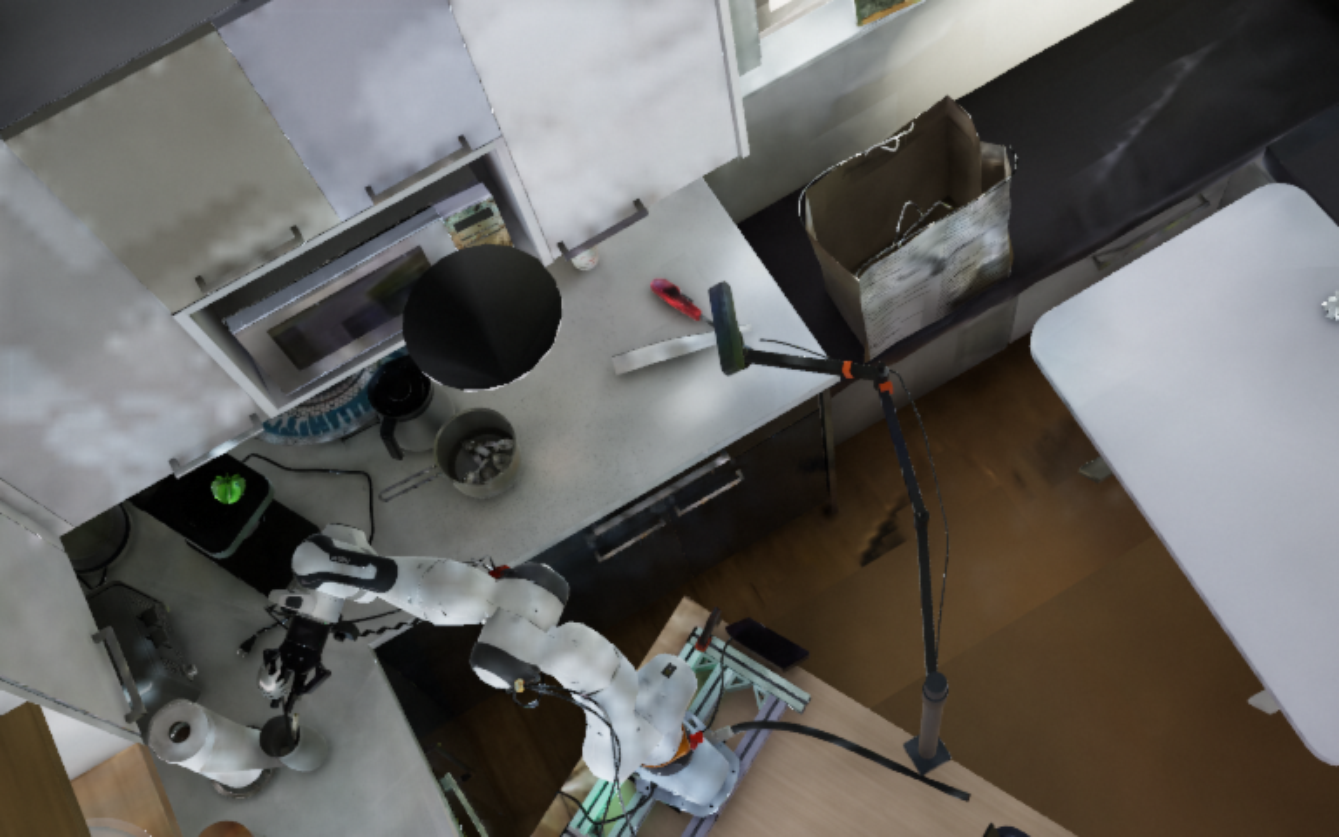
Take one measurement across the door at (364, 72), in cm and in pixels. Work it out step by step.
Physical size ≈ 28.4 cm
Edge pixels: (277, 122), (455, 22)
Apparent size = √((455 − 277)² + (122 − 22)²) = 204 px
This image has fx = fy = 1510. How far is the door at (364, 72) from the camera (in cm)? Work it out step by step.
Depth = focal length × physical size / apparent size = 1510 × 28.4 / 204 = 210.2 cm
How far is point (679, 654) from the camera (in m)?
3.138
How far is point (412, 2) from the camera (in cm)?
203.4
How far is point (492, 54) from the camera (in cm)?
221.1
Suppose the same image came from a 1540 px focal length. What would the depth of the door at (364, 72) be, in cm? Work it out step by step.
Depth = focal length × physical size / apparent size = 1540 × 28.4 / 204 = 214.4 cm
